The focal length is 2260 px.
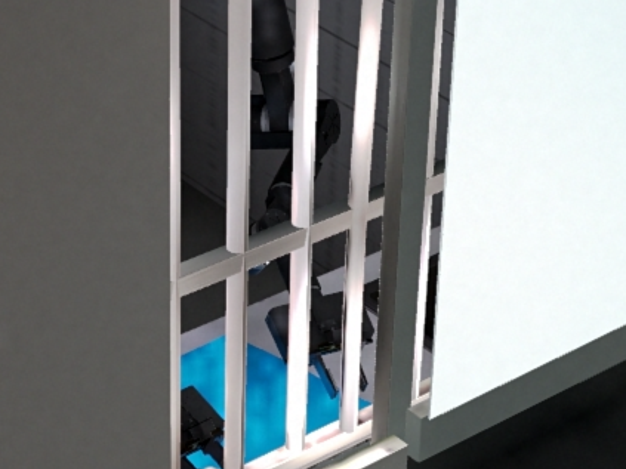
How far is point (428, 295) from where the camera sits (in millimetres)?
3832

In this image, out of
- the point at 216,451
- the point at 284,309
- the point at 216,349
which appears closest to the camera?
the point at 216,451

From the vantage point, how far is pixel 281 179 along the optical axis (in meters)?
3.547

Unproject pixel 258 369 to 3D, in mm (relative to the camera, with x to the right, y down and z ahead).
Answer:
(-85, 210, 3529)

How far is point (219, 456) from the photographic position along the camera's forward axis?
3.102 meters

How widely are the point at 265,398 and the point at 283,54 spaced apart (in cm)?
57.4

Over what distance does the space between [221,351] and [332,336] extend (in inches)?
12.61

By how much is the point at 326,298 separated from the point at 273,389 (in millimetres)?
204

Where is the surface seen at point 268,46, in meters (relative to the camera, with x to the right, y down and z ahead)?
(-0.071, -0.301, 3.635)

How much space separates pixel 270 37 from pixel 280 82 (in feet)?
0.287

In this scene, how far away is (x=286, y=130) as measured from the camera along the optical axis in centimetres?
369.7

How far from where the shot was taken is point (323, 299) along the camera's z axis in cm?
336.2

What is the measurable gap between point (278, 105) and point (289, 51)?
91 mm

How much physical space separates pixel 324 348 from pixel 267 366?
0.221 meters

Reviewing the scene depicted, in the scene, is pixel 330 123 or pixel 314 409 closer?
pixel 314 409

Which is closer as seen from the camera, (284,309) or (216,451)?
(216,451)

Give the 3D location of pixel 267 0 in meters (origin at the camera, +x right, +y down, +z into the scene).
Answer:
(-0.073, -0.371, 3.599)

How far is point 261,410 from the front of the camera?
135.31 inches

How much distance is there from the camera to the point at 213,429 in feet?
10.054

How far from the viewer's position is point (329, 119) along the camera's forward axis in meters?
3.702

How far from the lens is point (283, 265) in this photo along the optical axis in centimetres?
339.2

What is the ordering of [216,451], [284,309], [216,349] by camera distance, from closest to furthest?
[216,451] → [284,309] → [216,349]
